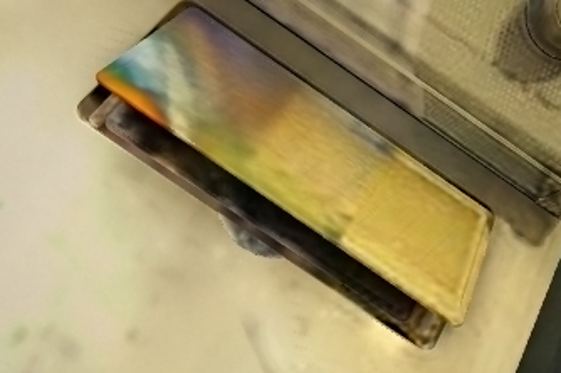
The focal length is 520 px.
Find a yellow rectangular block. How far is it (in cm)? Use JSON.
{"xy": [392, 199], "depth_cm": 27.9}
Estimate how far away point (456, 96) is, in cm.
26.8
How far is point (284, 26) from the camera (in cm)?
31.6
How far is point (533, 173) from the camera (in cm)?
30.1
